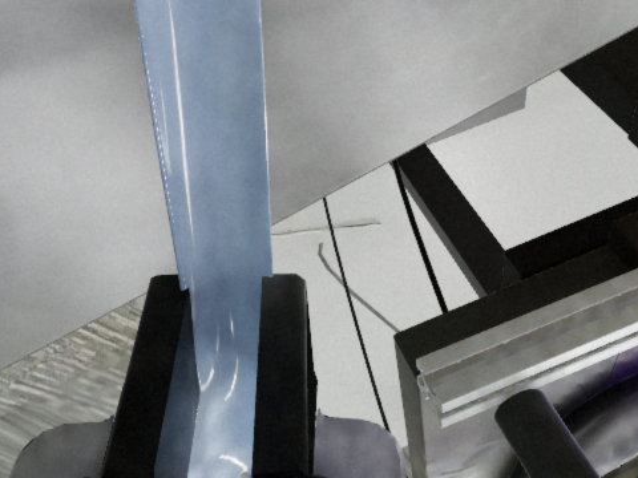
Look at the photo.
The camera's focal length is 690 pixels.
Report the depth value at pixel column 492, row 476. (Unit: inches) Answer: approx. 18.7 in
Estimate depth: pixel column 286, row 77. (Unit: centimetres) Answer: approx. 21.4 cm
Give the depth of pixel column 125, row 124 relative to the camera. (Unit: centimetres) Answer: approx. 20.5 cm
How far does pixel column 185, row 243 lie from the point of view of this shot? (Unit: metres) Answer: approx. 0.106 m
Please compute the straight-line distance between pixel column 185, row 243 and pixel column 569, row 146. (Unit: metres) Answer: approx. 1.783 m
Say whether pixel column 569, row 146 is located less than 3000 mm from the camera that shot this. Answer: yes
